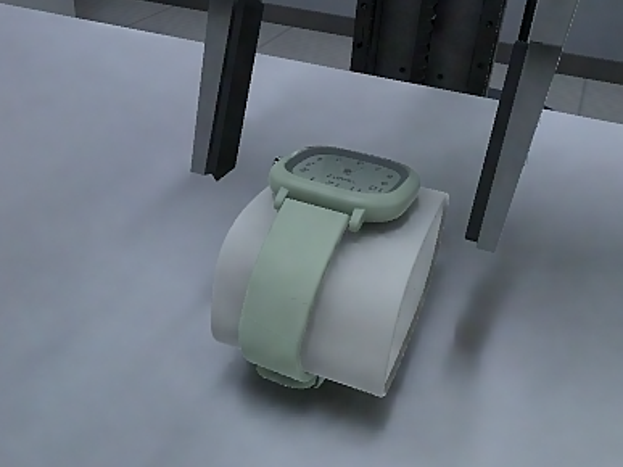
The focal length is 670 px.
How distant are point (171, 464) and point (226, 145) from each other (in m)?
0.078

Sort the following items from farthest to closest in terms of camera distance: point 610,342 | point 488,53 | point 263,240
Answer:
1. point 488,53
2. point 610,342
3. point 263,240

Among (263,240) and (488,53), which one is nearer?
(263,240)

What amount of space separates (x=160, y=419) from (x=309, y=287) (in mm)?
53

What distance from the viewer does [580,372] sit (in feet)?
0.616

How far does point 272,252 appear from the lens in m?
0.148

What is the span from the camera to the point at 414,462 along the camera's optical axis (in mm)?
159

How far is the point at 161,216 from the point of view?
237 millimetres

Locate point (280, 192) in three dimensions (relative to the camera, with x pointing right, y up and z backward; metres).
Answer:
(-0.007, 0.010, -0.157)

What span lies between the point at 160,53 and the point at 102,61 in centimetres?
3.4

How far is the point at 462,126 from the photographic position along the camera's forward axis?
0.317m

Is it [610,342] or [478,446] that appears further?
[610,342]

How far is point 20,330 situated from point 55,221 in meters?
0.055

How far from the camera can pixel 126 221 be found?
23.2 cm

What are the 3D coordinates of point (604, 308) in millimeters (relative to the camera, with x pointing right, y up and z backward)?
(89, -22, -212)

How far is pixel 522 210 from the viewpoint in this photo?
0.843 feet

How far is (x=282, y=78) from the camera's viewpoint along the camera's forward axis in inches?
13.98
